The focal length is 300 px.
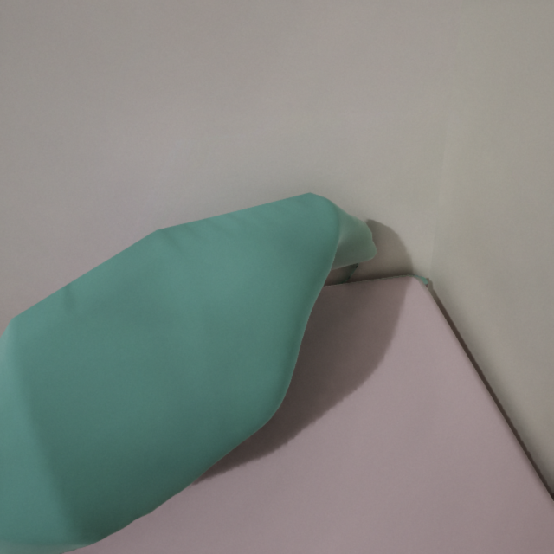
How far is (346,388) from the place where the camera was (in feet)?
0.642

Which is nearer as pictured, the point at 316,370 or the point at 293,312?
the point at 293,312

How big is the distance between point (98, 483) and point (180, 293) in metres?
0.068

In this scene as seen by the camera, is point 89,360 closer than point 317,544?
Yes

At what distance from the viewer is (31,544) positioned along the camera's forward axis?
0.316 feet

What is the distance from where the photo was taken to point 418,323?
0.226 metres

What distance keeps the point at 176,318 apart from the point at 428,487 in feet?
0.479

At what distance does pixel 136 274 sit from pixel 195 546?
13.7 cm

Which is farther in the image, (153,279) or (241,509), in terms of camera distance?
(241,509)

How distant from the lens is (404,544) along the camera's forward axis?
0.430ft

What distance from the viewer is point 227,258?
13.3 cm

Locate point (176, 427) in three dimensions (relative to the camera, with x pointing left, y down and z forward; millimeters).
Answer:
(36, 54, 107)

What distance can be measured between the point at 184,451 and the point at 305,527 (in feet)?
0.267

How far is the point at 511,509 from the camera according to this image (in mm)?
133

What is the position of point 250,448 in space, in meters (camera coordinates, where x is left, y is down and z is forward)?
(0.016, 0.103, 0.178)

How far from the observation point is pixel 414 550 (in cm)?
12.9

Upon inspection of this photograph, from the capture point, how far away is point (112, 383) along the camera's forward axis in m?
0.102

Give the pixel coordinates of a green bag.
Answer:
[93, 421]
